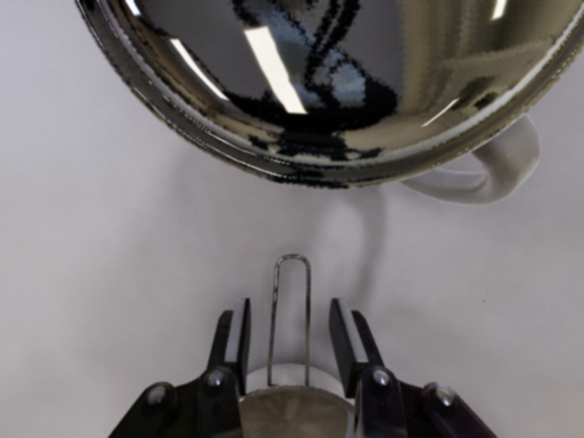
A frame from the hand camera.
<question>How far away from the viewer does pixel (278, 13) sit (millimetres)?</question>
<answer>Depth: 38 mm.</answer>
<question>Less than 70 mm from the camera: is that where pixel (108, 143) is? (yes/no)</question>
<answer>no</answer>
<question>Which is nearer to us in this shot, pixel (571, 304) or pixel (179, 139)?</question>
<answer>Should be pixel (179, 139).</answer>
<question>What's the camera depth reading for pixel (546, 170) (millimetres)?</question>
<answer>About 158 mm.</answer>
